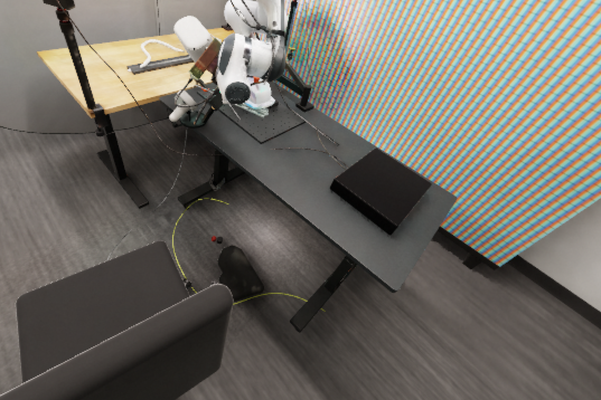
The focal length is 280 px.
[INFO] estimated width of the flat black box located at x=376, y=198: 0.27 m
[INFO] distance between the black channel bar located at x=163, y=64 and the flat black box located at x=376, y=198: 1.26 m
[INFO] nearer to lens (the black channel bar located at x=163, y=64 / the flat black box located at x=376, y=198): the flat black box
